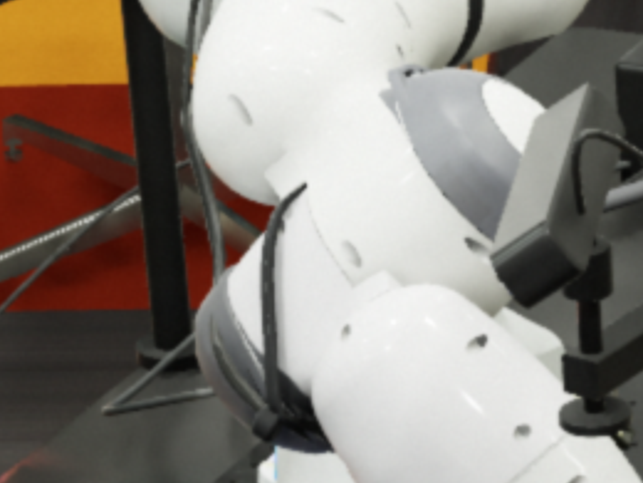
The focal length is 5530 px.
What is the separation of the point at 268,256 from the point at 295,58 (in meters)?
0.10

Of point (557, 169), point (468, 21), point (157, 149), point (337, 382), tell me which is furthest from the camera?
point (157, 149)

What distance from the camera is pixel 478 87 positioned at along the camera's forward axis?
2687 mm

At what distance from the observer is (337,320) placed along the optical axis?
8.798ft

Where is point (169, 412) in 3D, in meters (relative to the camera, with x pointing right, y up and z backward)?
(-0.094, -0.105, -3.412)

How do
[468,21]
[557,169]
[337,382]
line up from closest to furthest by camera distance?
1. [557,169]
2. [337,382]
3. [468,21]

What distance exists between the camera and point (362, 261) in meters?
2.68

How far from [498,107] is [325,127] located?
0.10 meters

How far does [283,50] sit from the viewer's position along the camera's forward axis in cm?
273.6

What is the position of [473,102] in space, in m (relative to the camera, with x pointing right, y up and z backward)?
(0.074, 0.067, -2.677)

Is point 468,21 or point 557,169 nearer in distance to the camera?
point 557,169

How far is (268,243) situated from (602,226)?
3.095 feet

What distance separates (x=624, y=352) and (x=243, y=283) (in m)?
0.28

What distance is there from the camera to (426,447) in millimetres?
2600

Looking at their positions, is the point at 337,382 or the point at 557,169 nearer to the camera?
the point at 557,169

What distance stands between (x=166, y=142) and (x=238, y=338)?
71.0 cm

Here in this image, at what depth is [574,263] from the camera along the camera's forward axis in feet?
7.84

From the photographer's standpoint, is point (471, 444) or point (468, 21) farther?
point (468, 21)

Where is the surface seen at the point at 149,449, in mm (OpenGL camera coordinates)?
(-105, -126, -3365)

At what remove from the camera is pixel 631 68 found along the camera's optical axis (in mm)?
3633

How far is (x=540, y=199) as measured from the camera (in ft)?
7.94

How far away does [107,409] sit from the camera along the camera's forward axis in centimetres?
332.2

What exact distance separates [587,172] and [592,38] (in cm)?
147.5
